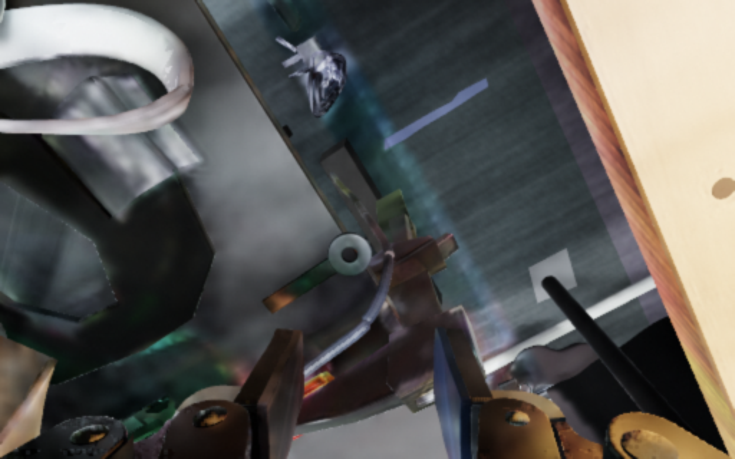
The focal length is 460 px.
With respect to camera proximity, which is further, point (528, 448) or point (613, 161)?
point (613, 161)

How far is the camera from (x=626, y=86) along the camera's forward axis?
0.159m

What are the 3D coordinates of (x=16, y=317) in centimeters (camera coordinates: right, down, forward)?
(-15.3, 3.9, 20.1)

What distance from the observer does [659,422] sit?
0.076 m

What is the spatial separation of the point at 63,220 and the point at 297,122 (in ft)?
2.788

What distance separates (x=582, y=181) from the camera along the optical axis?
105.8 cm

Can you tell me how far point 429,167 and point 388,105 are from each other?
0.545 feet

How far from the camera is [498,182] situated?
1.057 metres

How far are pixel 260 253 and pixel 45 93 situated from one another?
101mm

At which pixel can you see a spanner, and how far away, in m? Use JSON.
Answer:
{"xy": [292, 290], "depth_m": 0.202}

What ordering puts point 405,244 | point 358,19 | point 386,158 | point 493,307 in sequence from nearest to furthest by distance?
point 405,244 → point 358,19 → point 386,158 → point 493,307

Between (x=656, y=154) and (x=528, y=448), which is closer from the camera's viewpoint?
(x=528, y=448)

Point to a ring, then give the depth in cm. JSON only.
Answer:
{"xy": [86, 25], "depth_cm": 16.0}

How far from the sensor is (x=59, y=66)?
17.1 cm

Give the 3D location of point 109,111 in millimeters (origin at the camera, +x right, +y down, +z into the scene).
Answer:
(-95, -44, 171)

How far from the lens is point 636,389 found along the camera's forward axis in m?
0.756

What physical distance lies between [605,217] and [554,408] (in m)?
1.130

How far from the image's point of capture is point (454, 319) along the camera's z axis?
181 mm

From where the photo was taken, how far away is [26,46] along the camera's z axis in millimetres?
164
